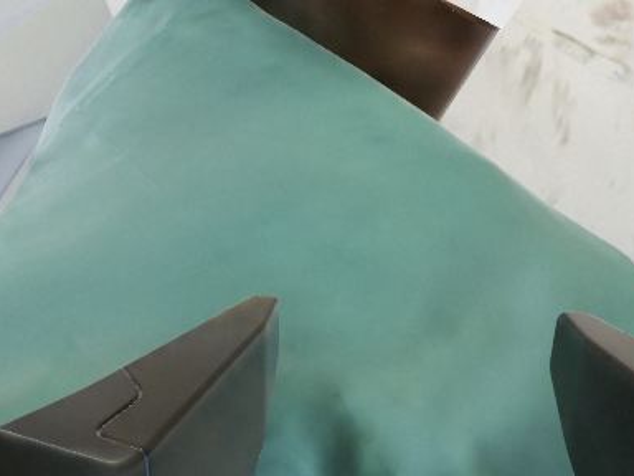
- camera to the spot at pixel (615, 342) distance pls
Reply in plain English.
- In this image, the depth of the spot at pixel (615, 342) is roughly 9.1 cm.
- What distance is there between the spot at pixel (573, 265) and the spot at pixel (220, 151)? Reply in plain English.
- The segment joining the spot at pixel (573, 265) and the spot at pixel (220, 151) has a length of 10.1 cm.
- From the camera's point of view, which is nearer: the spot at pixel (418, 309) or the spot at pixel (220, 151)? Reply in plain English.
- In the comparison between the spot at pixel (418, 309) and the spot at pixel (220, 151), the closer to the camera is the spot at pixel (418, 309).
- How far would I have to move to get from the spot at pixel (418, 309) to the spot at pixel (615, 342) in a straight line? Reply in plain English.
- The distance from the spot at pixel (418, 309) to the spot at pixel (615, 342) is 6.1 cm.
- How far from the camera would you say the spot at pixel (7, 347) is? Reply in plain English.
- From the viewpoint of this photo, the spot at pixel (7, 347) is 14.0 cm away.
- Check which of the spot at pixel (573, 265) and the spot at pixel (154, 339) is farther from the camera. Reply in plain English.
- Comparing the spot at pixel (573, 265) with the spot at pixel (154, 339), the object at greater depth is the spot at pixel (573, 265).
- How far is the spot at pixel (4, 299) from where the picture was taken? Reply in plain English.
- The spot at pixel (4, 299) appears at a camera distance of 15.0 cm.
